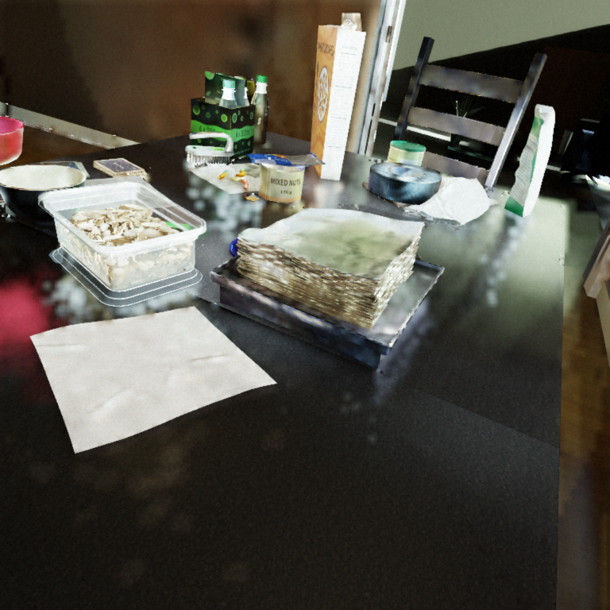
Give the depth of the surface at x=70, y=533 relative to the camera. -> About 11.2 inches
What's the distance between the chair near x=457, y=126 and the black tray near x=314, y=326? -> About 51.0 inches
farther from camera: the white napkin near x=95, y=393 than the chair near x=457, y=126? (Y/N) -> N
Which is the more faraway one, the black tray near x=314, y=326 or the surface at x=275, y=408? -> The black tray near x=314, y=326
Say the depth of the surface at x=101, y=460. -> About 13.0 inches
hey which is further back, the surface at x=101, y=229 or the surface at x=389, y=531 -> The surface at x=101, y=229
